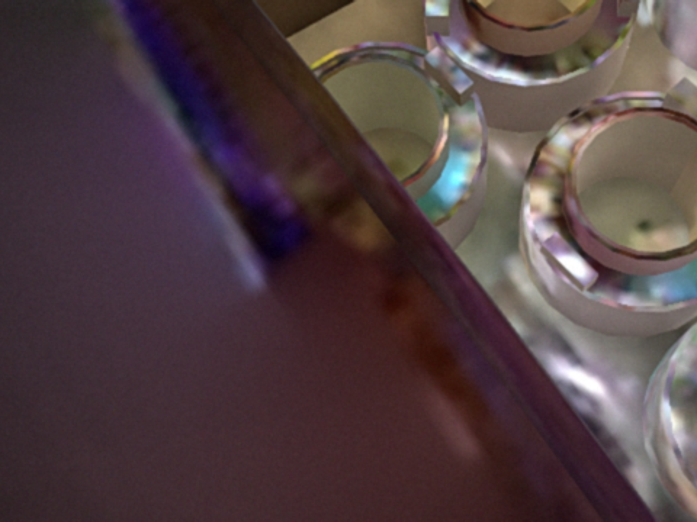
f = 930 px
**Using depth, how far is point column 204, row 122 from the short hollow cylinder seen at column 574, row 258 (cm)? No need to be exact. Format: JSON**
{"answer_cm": 10}

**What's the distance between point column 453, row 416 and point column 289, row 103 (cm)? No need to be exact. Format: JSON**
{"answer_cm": 5}

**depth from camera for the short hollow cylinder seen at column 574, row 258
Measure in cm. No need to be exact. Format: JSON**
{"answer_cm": 21}

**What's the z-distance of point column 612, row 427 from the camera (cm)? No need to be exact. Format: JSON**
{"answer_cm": 23}

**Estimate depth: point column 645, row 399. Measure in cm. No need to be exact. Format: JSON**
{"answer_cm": 23}

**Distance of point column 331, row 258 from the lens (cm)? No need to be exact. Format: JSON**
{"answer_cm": 14}

